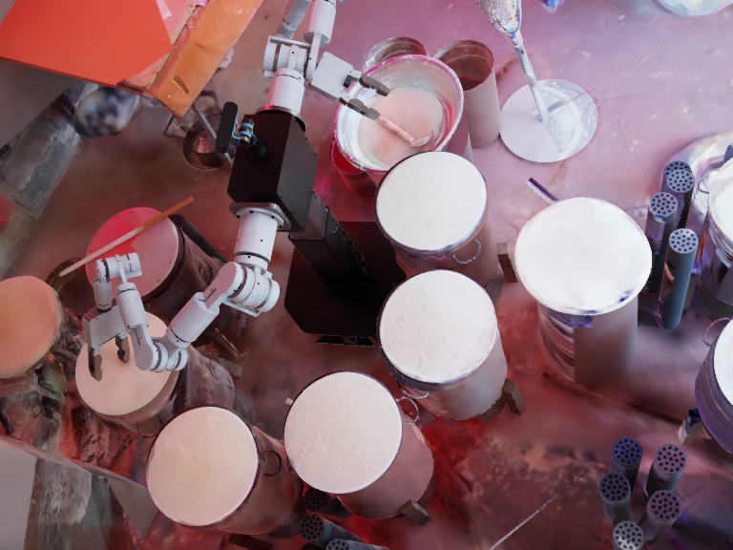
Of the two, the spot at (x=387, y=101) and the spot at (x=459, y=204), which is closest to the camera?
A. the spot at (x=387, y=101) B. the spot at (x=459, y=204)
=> B. the spot at (x=459, y=204)
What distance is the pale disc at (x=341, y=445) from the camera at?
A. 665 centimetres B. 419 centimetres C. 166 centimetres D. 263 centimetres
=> D. 263 centimetres
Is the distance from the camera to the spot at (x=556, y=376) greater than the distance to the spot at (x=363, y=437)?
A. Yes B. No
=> A. Yes
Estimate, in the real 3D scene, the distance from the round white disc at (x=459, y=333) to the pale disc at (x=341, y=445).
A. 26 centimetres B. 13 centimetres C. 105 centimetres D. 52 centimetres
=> D. 52 centimetres
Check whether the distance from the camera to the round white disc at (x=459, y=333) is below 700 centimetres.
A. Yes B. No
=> A. Yes
